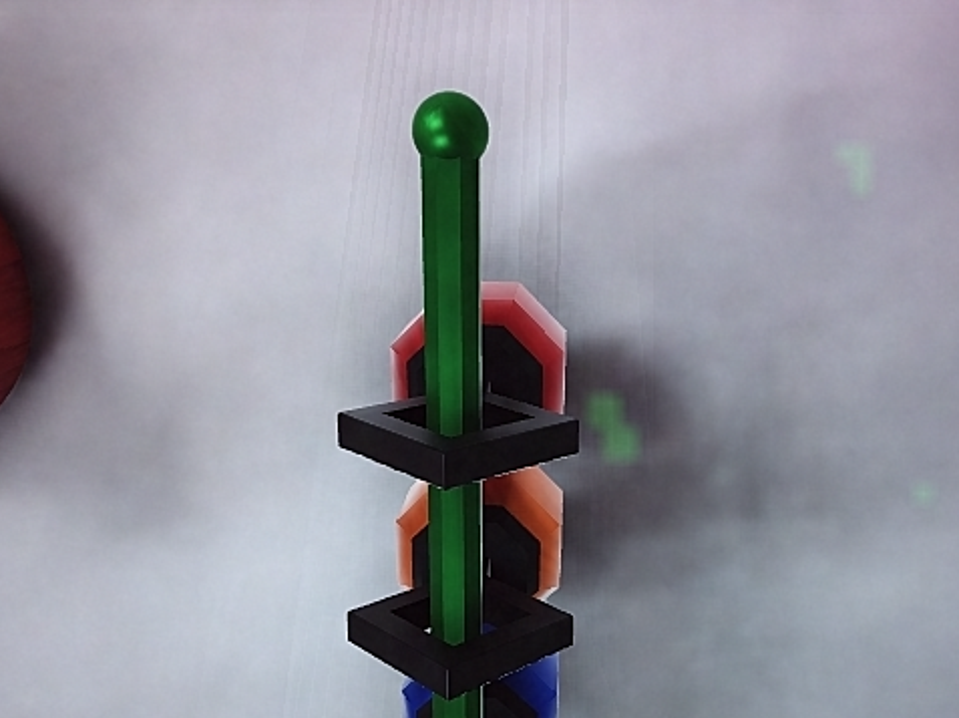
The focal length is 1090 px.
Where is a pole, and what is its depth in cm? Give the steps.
Location: (457, 344)
Edges: (450, 90), (450, 435)
Apparent size = 435 − 90 = 345 px
Physical size ≈ 2.4 cm
Depth = focal length × physical size / apparent size = 1090 × 2.4 / 345 = 7.6 cm
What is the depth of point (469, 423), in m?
0.08
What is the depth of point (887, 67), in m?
0.12
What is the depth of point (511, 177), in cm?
12.0
